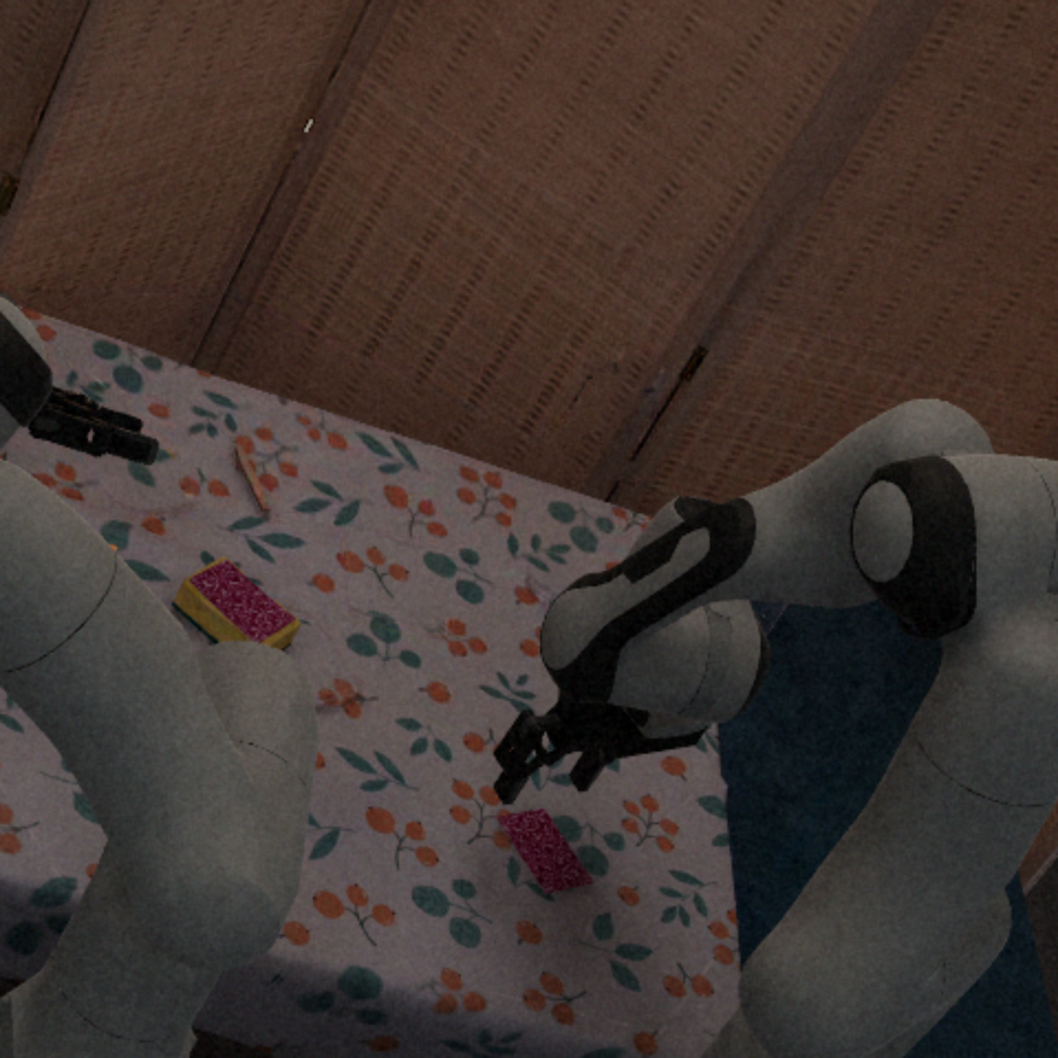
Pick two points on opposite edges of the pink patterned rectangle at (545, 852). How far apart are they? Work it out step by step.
Real span ≈ 8.4 cm
Endpoints: (519, 813), (569, 888)
Span in the image = √((569 − 519)² + (888 − 813)²) = 90 px
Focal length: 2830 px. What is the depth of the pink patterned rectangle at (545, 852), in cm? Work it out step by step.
Depth = focal length × real span / span in the image = 2830 × 8.4 / 90 = 264.1 cm
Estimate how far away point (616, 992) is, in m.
2.408
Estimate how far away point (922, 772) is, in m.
1.904
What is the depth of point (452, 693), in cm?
260.3
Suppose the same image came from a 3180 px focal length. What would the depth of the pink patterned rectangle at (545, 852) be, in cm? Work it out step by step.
Depth = focal length × real span / span in the image = 3180 × 8.4 / 90 = 296.8 cm
